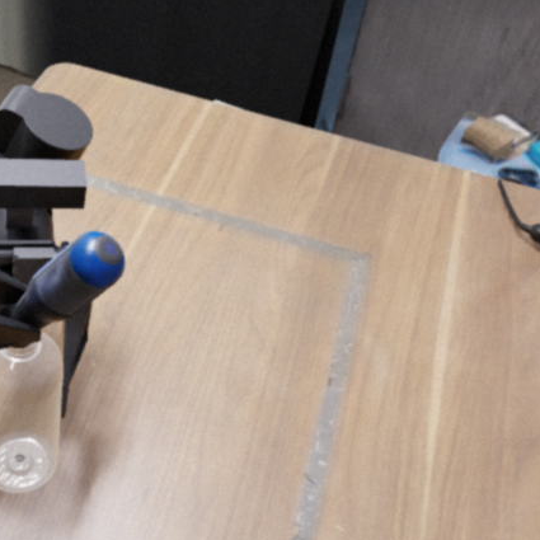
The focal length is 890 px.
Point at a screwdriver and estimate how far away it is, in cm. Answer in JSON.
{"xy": [61, 295], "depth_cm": 49.8}
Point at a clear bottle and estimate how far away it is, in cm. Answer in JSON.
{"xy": [32, 371], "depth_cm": 62.1}
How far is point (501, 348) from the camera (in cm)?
91.4
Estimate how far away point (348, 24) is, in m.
2.322
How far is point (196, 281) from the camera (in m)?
0.930
